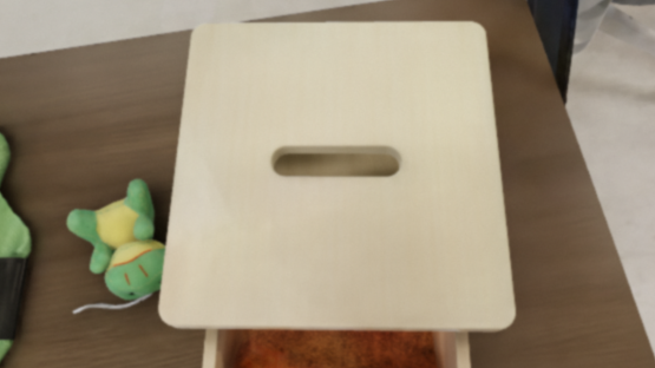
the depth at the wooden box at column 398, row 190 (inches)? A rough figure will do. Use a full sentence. The wooden box at column 398, row 190 has a depth from the camera of 10 inches.
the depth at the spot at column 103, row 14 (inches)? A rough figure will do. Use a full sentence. The spot at column 103, row 14 has a depth from the camera of 51 inches.
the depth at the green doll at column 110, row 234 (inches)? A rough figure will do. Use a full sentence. The green doll at column 110, row 234 has a depth from the camera of 13 inches.
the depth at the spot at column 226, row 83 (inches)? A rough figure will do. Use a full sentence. The spot at column 226, row 83 has a depth from the camera of 11 inches.
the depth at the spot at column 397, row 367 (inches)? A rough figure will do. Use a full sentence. The spot at column 397, row 367 has a depth from the camera of 11 inches.
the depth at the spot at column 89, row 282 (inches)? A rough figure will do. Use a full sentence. The spot at column 89, row 282 has a depth from the camera of 14 inches.
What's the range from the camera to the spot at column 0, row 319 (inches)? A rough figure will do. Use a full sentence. The camera sees the spot at column 0, row 319 at a depth of 13 inches.
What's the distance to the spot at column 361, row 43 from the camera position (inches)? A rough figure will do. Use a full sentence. The camera is separated from the spot at column 361, row 43 by 11 inches.
